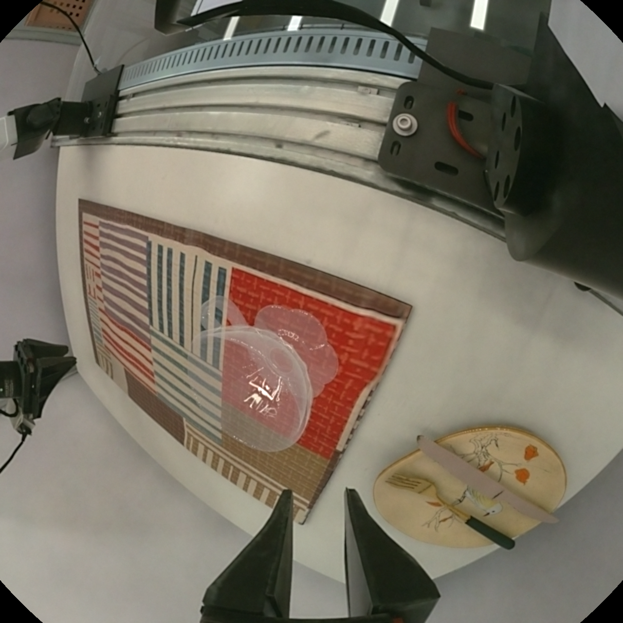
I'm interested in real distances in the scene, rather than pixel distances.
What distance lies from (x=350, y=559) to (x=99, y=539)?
2.338 feet

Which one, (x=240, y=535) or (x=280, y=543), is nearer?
(x=280, y=543)

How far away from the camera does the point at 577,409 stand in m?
0.158

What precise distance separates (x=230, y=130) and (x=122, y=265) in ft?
0.892

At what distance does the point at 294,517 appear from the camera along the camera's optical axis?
361 mm

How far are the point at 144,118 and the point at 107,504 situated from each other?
807 mm

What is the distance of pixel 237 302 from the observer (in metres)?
0.275

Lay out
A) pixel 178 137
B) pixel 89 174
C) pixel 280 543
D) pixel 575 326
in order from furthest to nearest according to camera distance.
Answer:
pixel 89 174, pixel 178 137, pixel 575 326, pixel 280 543

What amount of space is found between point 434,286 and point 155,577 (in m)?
0.755

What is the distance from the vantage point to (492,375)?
19.0 cm

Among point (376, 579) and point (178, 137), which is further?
point (178, 137)

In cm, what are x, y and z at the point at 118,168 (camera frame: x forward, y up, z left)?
(31.3, 21.1, 28.6)

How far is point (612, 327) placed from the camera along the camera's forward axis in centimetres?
13.1

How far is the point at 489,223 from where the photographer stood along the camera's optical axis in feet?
0.524

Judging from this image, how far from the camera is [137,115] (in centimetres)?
27.8

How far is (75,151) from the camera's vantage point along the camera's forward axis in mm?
372

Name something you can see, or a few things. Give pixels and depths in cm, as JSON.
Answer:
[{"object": "knife", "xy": [428, 447], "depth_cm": 19.6}, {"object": "utensil", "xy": [485, 531], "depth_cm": 19.4}]

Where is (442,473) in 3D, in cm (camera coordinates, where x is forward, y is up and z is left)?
(22.5, -15.8, -12.7)
